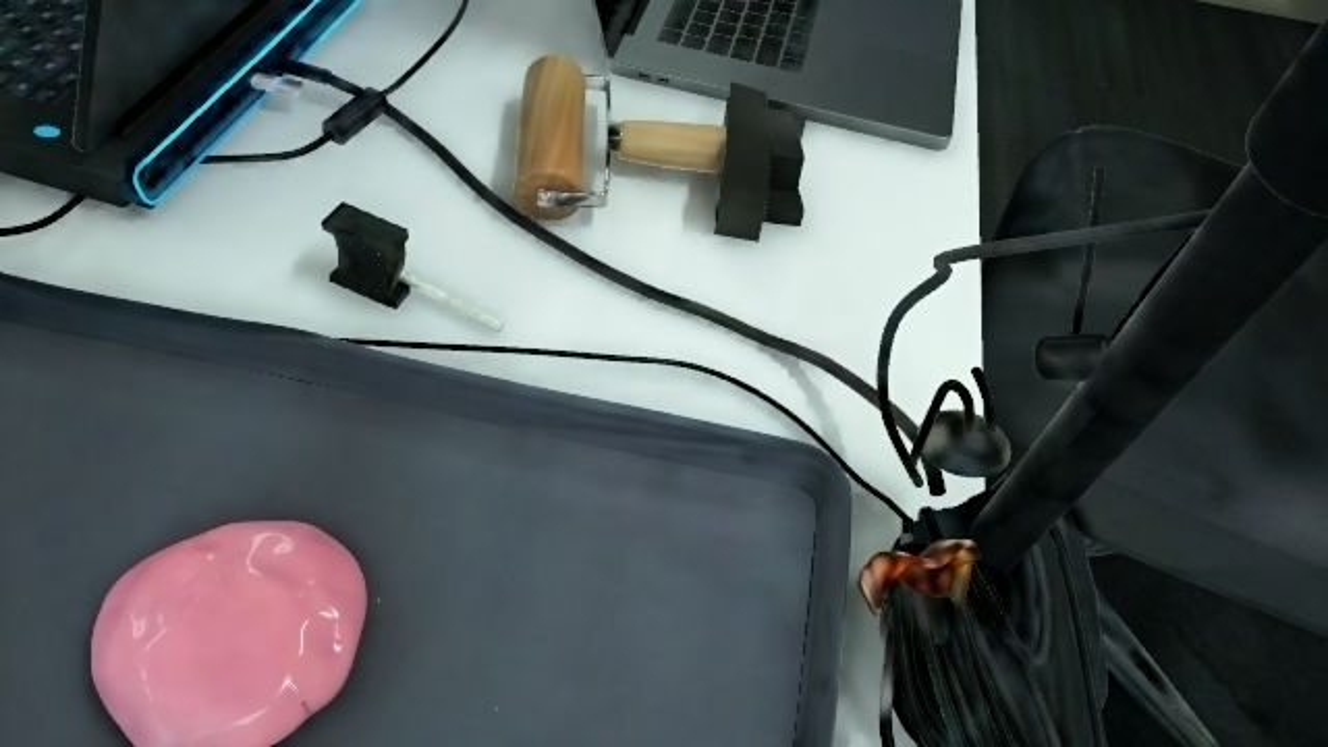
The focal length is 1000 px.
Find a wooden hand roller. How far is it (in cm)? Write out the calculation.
Position in the image: (745, 179)
Edge pixels: (516, 134), (802, 164)
Span in the image = sqrt((802 - 516)^2 + (164 - 134)^2) = 288 px
Physical span ≈ 17.8 cm
Distance = focal length * physical span / span in the image = 1000 * 17.8 / 288 = 61.8 cm
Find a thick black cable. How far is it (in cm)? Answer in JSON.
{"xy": [503, 210], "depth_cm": 61.0}
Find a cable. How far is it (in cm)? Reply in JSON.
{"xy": [922, 291], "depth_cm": 33.8}
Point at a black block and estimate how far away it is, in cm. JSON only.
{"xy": [362, 237], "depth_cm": 52.8}
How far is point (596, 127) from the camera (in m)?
0.69
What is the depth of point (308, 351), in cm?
50.4
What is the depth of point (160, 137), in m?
0.58
